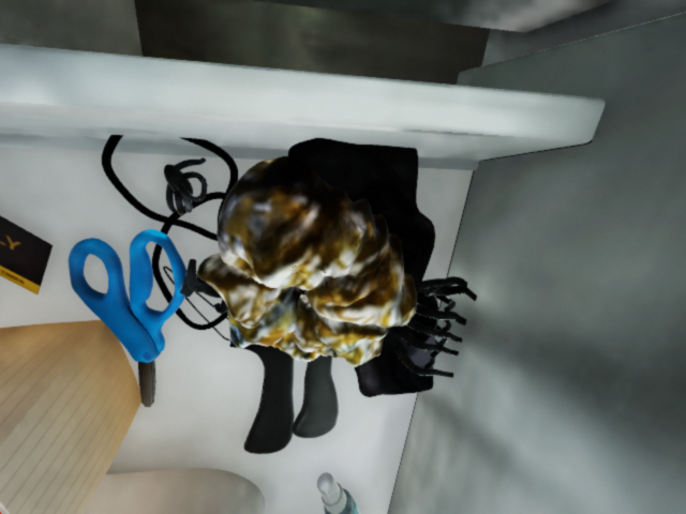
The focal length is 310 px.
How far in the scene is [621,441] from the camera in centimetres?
10.5

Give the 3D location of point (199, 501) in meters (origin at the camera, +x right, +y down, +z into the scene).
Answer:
(-0.112, 0.191, 0.233)

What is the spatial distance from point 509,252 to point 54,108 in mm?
186

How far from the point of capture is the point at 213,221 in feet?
0.561

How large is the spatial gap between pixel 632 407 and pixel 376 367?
0.434 feet

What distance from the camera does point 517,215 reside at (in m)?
0.151

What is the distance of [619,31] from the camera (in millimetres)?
107

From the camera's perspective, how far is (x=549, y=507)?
0.432 feet

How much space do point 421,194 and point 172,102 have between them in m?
0.138

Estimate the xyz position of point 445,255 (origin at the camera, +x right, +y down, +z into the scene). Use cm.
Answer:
(6.7, -0.1, 20.6)

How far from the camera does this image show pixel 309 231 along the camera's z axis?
0.124 metres

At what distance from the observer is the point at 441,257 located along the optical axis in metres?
0.206

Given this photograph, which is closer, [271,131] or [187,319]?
[271,131]

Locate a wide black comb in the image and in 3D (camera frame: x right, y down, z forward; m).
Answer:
[268, 417], at (-0.057, 0.122, 0.229)

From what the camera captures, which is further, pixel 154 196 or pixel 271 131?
pixel 154 196

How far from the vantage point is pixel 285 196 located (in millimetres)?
123

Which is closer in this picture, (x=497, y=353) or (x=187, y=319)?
(x=497, y=353)

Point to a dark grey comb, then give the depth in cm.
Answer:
[310, 422], 24.0 cm

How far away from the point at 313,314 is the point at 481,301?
0.312 ft
